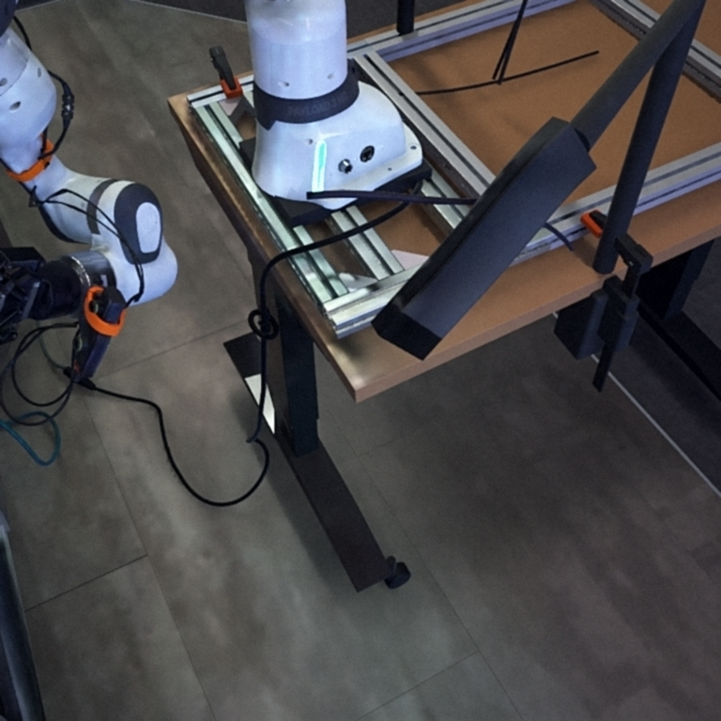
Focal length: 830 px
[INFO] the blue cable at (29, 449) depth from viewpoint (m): 1.49
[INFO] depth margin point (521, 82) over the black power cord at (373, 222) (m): 0.29
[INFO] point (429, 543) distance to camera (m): 1.61
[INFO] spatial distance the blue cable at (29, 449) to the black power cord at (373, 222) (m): 0.85
